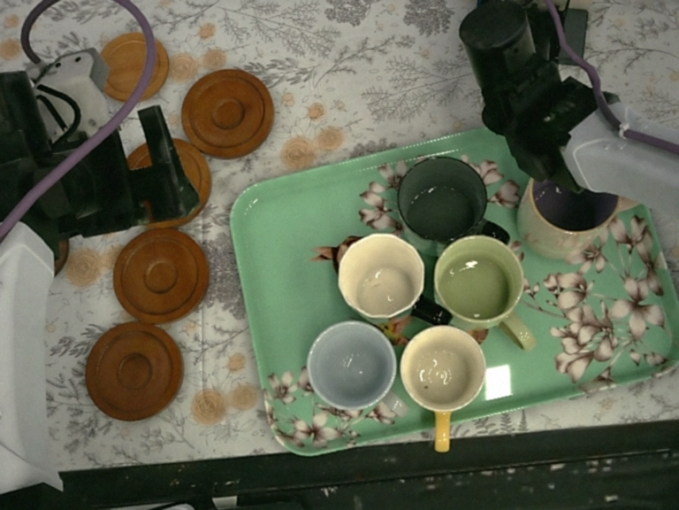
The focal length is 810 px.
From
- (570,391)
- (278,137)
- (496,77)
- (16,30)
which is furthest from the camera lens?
(16,30)

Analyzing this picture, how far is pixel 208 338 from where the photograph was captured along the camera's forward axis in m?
0.911

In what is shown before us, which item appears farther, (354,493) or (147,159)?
(147,159)

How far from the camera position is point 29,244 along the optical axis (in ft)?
1.731

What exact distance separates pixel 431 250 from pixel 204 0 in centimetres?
42.9

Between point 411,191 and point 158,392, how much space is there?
0.353 meters

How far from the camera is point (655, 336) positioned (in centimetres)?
86.0

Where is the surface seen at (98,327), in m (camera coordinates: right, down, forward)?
(-0.274, 0.082, 0.927)

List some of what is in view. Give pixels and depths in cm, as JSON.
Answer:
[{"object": "brown coaster", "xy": [228, 122], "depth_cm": 95.8}, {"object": "light blue cup", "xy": [364, 360], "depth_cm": 86.1}, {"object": "light green cup", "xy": [471, 286], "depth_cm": 88.4}, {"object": "yellow cup", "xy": [449, 370], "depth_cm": 86.6}]

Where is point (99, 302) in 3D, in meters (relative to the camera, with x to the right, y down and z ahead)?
(-0.275, 0.054, 0.933)

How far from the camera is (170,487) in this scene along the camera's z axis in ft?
2.927

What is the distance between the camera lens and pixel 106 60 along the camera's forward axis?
99.1 centimetres

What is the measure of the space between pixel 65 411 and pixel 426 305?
0.427 metres

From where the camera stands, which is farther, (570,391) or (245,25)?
(245,25)

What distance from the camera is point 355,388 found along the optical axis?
2.803ft

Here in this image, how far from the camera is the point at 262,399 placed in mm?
891

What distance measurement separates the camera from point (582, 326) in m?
0.868

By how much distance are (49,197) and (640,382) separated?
2.027ft
